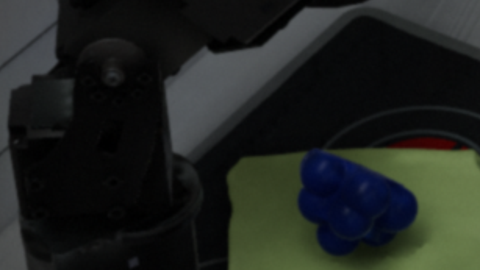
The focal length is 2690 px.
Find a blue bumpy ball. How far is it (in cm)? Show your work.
Position in the image: (325, 197)
Endpoints: (300, 189), (397, 232)
Size in pixels = √((397 - 300)² + (232 - 189)²) = 106 px
Real size ≈ 4.0 cm
Distance from the camera = focal length · real size / size in pixels = 2690 · 4.0 / 106 = 101.5 cm
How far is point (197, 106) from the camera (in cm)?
111.6
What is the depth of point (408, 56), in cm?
112.8
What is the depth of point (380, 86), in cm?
111.4
